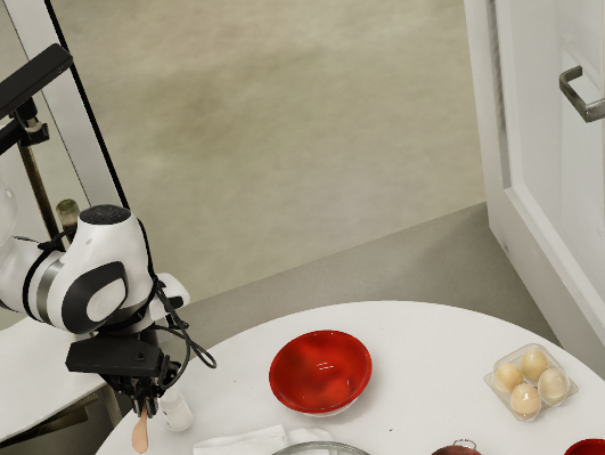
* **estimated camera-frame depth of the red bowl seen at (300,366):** 207 cm
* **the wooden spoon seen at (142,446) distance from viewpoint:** 187 cm
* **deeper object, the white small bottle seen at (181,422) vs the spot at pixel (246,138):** the spot at pixel (246,138)
